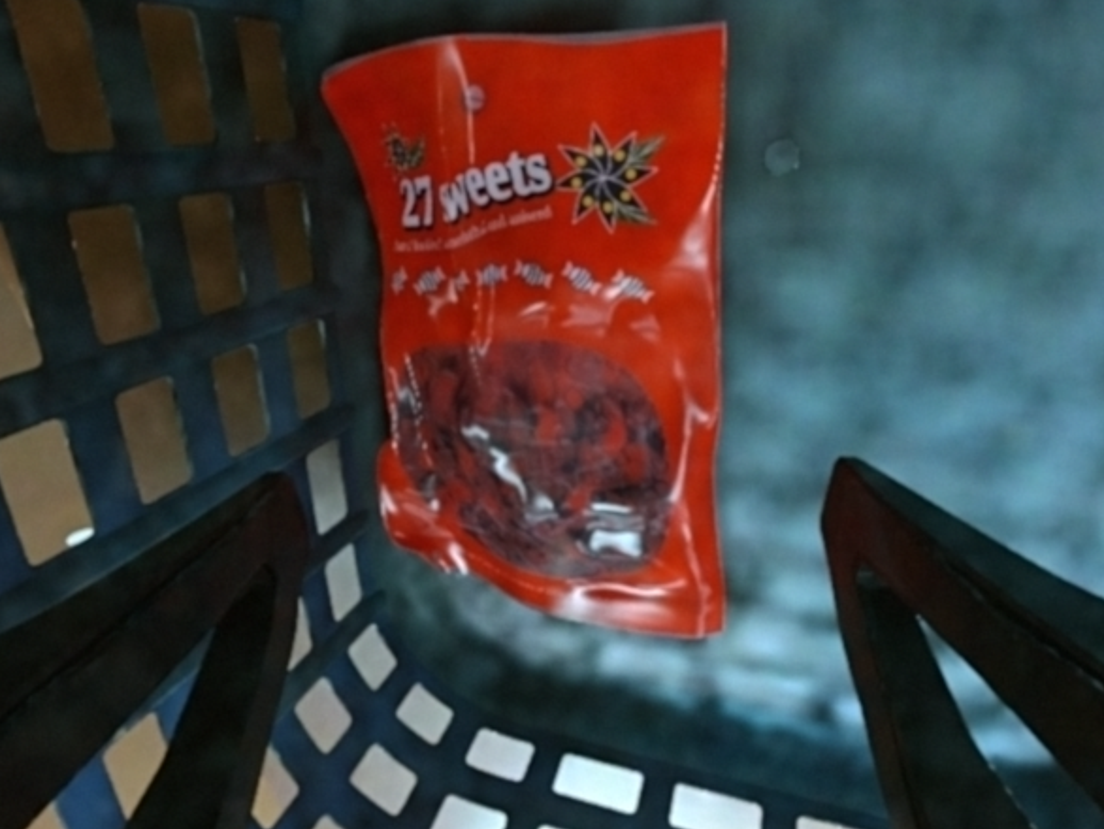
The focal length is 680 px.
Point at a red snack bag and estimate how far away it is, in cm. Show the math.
Pixel: (573, 407)
Endpoints: (382, 329), (719, 329)
Span in the image = 719 - 382 = 337 px
True span ≈ 8.9 cm
Depth = focal length · true span / span in the image = 680 · 8.9 / 337 = 18.0 cm
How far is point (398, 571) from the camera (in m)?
0.229
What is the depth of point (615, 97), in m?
0.141
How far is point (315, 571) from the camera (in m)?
0.196
